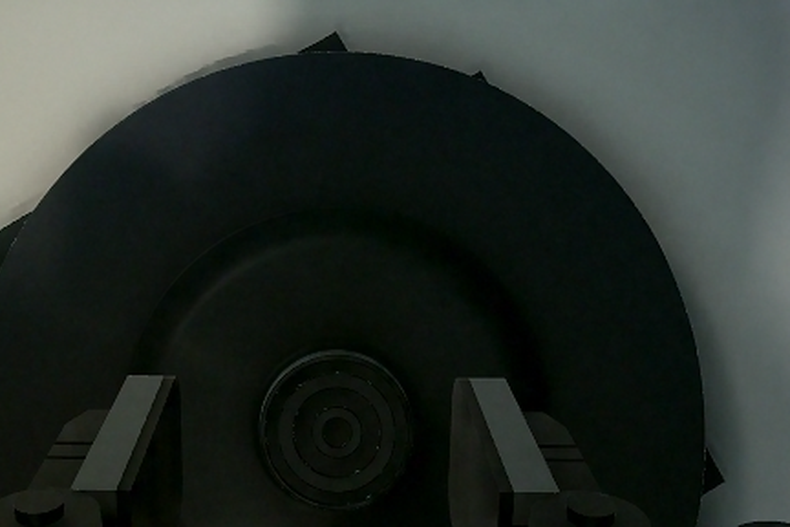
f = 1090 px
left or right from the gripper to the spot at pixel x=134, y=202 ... left
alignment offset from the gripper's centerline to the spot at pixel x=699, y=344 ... 0.081 m right; 0.013 m down
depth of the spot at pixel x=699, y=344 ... 0.232 m
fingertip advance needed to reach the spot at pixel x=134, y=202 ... 0.074 m
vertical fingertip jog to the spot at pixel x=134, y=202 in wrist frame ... 0.020 m up
